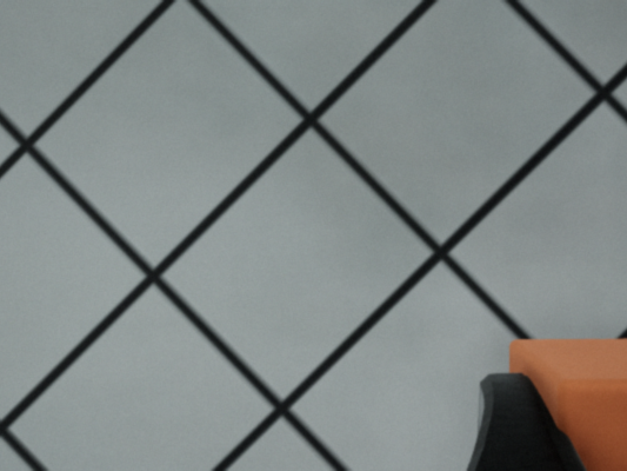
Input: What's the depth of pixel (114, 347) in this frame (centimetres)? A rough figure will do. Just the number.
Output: 18
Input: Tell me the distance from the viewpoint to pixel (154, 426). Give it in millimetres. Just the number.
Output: 184
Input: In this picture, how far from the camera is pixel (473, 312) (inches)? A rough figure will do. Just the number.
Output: 7
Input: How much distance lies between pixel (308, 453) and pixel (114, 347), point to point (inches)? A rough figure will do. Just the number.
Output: 2
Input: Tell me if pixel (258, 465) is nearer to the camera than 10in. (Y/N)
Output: Y
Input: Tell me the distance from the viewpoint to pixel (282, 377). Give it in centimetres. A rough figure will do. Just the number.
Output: 18
